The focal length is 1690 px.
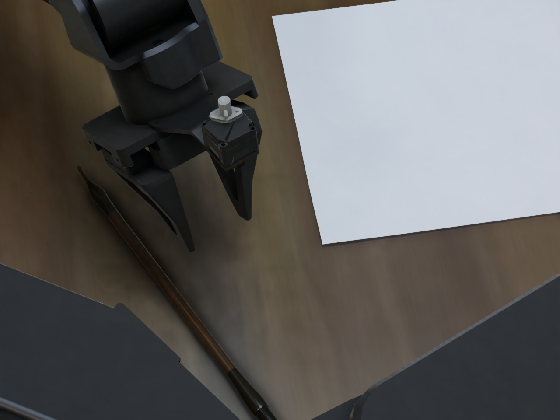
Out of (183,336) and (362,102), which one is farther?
(362,102)

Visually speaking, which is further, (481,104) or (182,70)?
(481,104)

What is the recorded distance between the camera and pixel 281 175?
1.208 meters

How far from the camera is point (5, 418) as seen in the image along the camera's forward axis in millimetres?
586

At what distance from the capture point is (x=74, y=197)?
1197mm

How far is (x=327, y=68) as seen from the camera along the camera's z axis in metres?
1.260

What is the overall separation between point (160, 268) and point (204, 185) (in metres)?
0.080

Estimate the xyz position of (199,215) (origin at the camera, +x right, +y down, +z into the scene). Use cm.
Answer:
(-5.7, 0.4, 118.9)

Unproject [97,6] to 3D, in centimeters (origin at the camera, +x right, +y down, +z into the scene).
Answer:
(-11.0, -12.3, 101.6)

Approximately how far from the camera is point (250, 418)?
1.101 meters

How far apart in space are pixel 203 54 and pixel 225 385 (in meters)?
0.221

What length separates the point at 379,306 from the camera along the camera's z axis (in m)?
1.149

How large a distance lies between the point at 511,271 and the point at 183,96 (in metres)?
0.269

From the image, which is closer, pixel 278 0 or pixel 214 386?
pixel 214 386

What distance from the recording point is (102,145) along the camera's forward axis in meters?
1.073

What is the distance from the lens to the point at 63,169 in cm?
121.0

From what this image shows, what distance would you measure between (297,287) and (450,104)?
0.632ft
